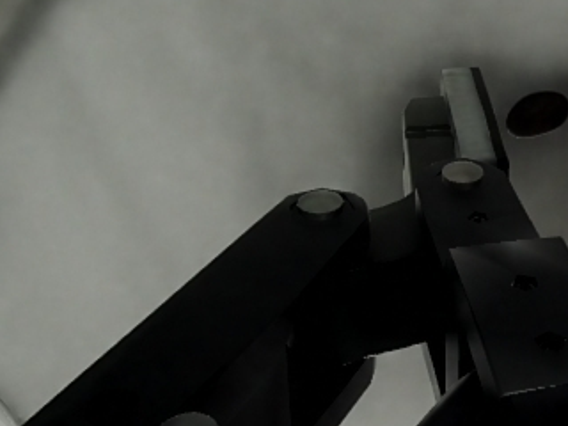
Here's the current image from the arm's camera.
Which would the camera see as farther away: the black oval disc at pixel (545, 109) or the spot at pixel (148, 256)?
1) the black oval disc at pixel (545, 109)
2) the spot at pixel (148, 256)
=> 2
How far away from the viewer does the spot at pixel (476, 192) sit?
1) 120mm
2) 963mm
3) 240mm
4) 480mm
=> 1
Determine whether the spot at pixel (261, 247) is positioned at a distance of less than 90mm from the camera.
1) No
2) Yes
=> 1
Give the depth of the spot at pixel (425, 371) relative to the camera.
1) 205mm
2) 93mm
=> 1
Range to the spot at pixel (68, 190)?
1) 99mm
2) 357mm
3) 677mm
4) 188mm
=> 4
